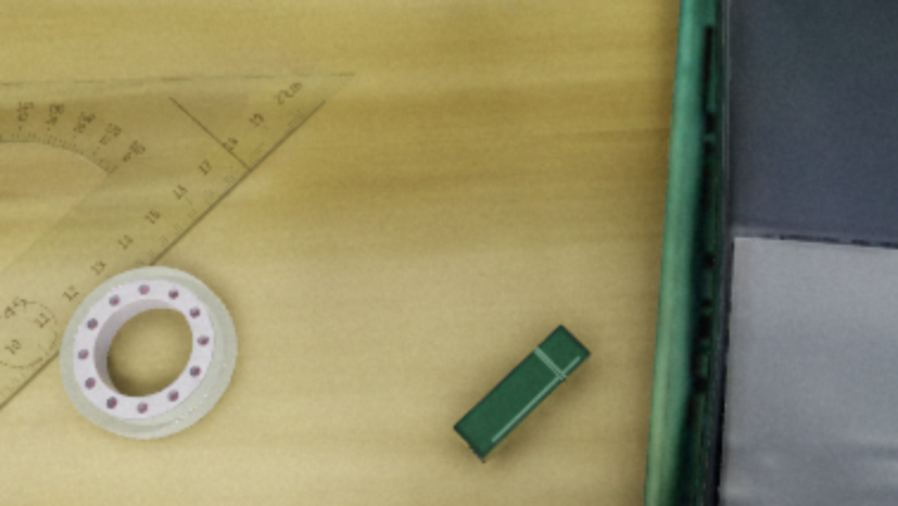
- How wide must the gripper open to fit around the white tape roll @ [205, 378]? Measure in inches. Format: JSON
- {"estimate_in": 1.7}
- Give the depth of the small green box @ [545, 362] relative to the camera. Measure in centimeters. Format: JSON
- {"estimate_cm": 29.2}
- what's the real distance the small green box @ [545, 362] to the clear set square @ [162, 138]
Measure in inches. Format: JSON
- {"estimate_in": 5.2}
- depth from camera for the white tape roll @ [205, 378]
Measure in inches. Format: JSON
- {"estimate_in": 11.6}
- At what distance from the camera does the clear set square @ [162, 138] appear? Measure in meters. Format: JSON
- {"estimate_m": 0.331}
